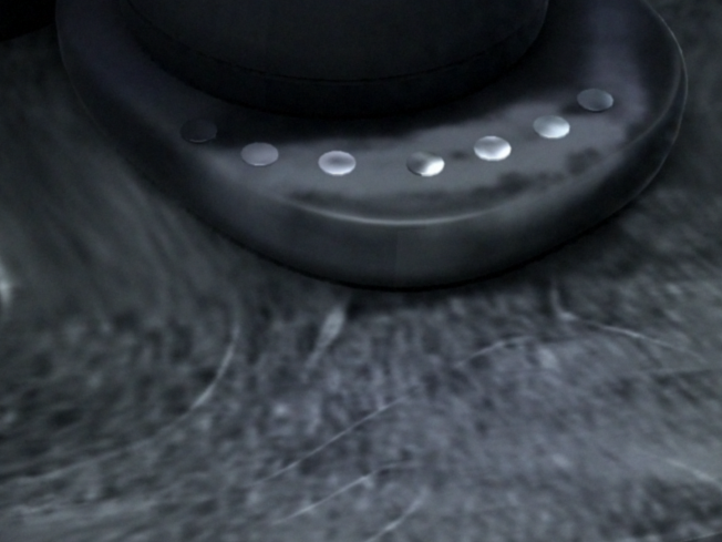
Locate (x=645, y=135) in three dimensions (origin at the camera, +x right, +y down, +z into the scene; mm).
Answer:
(83, -40, 781)

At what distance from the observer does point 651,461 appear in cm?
71.4

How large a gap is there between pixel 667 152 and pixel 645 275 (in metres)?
0.045

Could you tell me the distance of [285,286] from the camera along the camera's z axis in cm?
76.6

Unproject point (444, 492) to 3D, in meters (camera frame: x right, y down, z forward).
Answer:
(0.022, 0.058, 0.703)

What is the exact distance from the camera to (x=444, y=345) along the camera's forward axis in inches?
29.47

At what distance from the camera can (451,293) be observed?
2.514 ft

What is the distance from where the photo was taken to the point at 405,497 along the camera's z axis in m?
0.702

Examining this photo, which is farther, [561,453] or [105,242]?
[105,242]

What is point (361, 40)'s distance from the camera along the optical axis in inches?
29.97

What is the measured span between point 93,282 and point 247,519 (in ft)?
0.347

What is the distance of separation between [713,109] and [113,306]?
20.8 cm

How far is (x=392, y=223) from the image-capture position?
74.6 cm

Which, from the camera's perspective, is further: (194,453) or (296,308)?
(296,308)

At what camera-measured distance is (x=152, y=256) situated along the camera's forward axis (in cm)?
77.5

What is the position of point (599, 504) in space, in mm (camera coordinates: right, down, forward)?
(63, 62, 701)

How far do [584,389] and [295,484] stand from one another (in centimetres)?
8.8

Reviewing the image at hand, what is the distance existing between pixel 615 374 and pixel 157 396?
0.417 ft

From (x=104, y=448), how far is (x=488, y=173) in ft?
0.452

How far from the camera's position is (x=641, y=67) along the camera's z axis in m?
0.804
